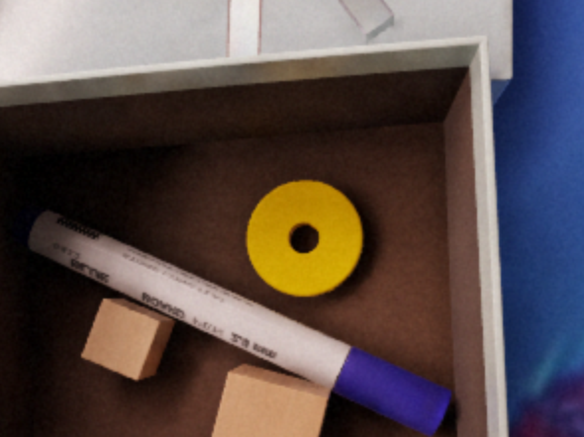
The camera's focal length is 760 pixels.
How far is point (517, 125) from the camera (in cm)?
23.7
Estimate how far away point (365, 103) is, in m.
0.21
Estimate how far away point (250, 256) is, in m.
0.24
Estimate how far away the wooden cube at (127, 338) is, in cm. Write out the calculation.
Real span ~ 2.4 cm
Edge pixels: (93, 325), (162, 352)
Apparent span = sqrt((162 - 93)**2 + (352 - 325)**2) = 74 px
Distance from the camera = focal length * real span / apparent span = 760 * 2.4 / 74 = 24.6 cm
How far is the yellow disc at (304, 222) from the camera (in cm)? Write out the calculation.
Real span ~ 3.6 cm
Edge pixels: (304, 179), (304, 296)
Apparent span = 296 - 179 = 117 px
Distance from the camera = focal length * real span / apparent span = 760 * 3.6 / 117 = 23.4 cm
